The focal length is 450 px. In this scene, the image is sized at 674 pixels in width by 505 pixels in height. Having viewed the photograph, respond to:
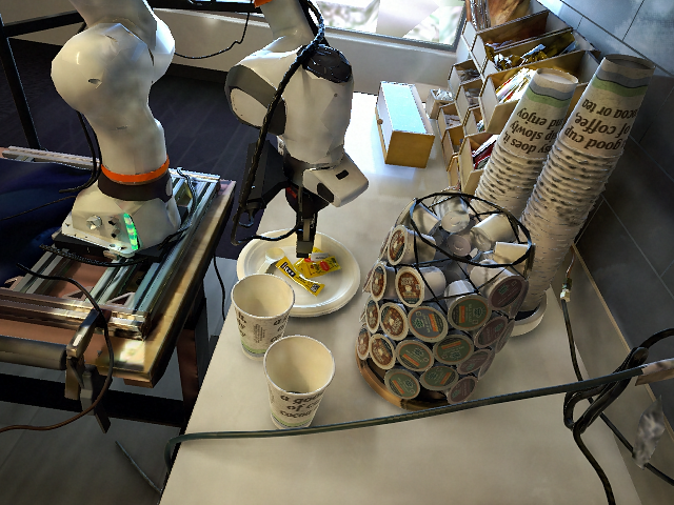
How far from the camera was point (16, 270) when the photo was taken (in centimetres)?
79.2

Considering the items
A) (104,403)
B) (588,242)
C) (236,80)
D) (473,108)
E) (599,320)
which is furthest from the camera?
(104,403)

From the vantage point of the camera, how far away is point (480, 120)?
1.120 meters

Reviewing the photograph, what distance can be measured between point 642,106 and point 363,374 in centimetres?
61.1

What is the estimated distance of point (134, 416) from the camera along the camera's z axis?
1328 millimetres

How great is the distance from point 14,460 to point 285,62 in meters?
1.449

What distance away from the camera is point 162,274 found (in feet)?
2.738

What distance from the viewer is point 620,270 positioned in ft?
2.391

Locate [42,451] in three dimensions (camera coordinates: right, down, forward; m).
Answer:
(-0.894, 0.606, 1.338)

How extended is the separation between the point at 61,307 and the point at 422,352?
0.606 m

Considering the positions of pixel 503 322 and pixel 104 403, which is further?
pixel 104 403

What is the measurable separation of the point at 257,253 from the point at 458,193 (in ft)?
1.323

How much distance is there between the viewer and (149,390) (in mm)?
1544

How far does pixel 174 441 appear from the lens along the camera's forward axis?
0.565 metres

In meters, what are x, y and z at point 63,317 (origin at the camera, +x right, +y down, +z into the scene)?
(-0.454, 0.108, 0.733)

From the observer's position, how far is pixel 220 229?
1.123 meters

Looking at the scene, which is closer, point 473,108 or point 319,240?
point 319,240
